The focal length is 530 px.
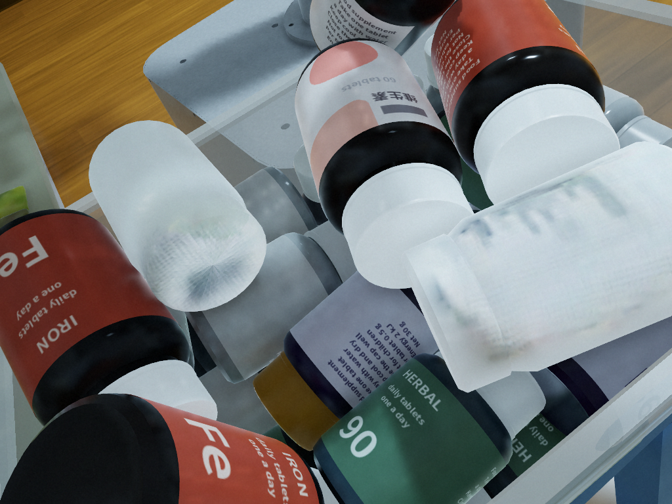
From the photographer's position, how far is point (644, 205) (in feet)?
0.48

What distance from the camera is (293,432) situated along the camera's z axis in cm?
21.5

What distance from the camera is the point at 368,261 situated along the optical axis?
0.632 feet

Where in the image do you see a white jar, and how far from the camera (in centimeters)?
(525, 314), 14.8 centimeters

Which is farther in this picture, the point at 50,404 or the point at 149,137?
the point at 149,137

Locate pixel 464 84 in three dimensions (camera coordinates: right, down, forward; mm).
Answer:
(50, -65, 208)

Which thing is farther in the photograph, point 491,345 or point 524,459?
point 524,459

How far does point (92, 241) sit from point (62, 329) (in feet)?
0.15

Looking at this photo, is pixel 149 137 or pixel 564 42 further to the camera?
pixel 149 137

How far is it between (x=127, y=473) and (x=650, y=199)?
152 millimetres

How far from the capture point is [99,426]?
0.14m

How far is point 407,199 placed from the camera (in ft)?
0.58

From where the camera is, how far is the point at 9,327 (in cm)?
19.5

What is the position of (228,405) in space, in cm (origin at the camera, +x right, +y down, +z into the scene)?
(-5.4, 7.6, 26.5)

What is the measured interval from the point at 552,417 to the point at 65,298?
0.19 meters

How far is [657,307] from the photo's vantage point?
0.498 feet

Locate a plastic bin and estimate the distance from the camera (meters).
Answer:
(644, 398), 0.139 meters

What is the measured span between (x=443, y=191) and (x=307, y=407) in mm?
102

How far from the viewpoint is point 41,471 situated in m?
0.14
